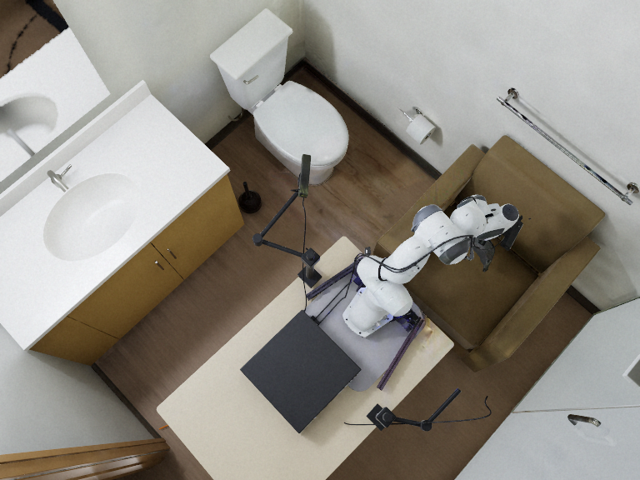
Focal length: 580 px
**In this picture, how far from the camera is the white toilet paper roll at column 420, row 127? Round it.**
10 ft

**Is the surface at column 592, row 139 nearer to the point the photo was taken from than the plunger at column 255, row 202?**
yes

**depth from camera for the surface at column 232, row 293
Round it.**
11 ft

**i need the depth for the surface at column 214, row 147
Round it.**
12 ft

